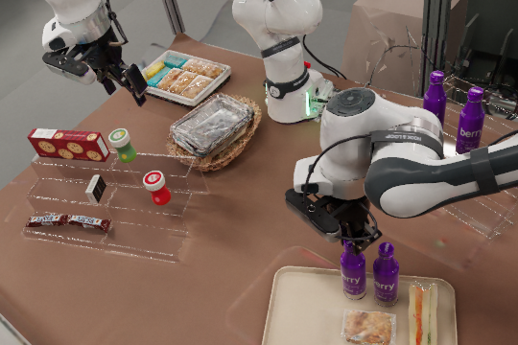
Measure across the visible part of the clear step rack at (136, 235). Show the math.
True span ≈ 28.1 cm
Edges: (150, 258), (163, 154)
Apparent span = √((163 − 150)² + (258 − 154)²) = 105 px
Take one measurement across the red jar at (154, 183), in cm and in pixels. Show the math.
True span ≈ 9.5 cm
Edges: (149, 171), (165, 204)
Apparent span = √((165 − 149)² + (204 − 171)²) = 37 px
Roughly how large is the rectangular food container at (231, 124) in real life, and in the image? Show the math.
True span ≈ 22.9 cm
Edges: (183, 147), (242, 102)
Apparent span = √((242 − 183)² + (147 − 102)²) = 74 px
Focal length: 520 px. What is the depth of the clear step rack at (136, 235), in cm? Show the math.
Distance = focal length × true span ÷ apparent span = 520 × 28.1 ÷ 105 = 139.2 cm
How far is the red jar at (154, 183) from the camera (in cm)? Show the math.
Distance = focal length × true span ÷ apparent span = 520 × 9.5 ÷ 37 = 133.5 cm
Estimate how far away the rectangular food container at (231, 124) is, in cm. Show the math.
Distance = focal length × true span ÷ apparent span = 520 × 22.9 ÷ 74 = 160.9 cm
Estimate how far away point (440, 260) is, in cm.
116.2
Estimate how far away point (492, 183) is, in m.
0.661
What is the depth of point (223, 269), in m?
1.301
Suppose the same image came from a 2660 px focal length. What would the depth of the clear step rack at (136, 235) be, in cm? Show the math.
Distance = focal length × true span ÷ apparent span = 2660 × 28.1 ÷ 105 = 711.9 cm
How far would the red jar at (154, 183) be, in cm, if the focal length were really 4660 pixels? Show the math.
Distance = focal length × true span ÷ apparent span = 4660 × 9.5 ÷ 37 = 1196.5 cm
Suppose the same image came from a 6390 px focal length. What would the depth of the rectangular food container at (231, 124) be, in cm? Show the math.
Distance = focal length × true span ÷ apparent span = 6390 × 22.9 ÷ 74 = 1977.4 cm
